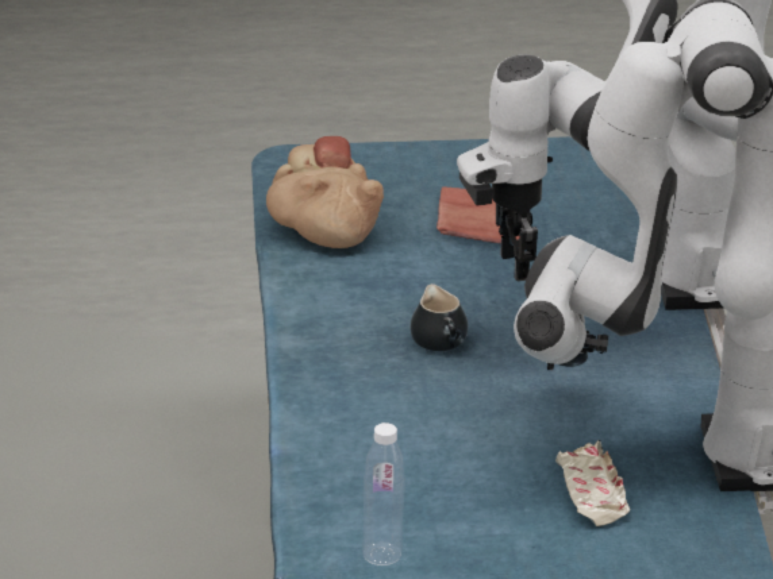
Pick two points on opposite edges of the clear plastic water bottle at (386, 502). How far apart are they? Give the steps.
Actual size ≈ 5.6 cm
Edge pixels: (363, 502), (403, 503)
Size in the image = √((403 - 363)² + (503 - 502)²) = 40 px
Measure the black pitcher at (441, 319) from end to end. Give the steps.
Actual size ≈ 9.6 cm
Edge pixels: (427, 349), (454, 295)
Size in the image = √((454 - 427)² + (349 - 295)²) = 60 px
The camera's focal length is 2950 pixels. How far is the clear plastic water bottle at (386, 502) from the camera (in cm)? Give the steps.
Distance = focal length · actual size / size in the image = 2950 · 5.6 / 40 = 413.0 cm
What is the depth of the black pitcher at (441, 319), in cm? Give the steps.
Distance = focal length · actual size / size in the image = 2950 · 9.6 / 60 = 472.0 cm
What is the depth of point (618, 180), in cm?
406.6
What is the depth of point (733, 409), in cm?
427.9
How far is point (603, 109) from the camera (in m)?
4.036
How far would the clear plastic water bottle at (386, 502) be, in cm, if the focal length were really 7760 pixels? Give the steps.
Distance = focal length · actual size / size in the image = 7760 · 5.6 / 40 = 1086.4 cm
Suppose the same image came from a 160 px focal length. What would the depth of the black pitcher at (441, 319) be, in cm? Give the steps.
Distance = focal length · actual size / size in the image = 160 · 9.6 / 60 = 25.6 cm
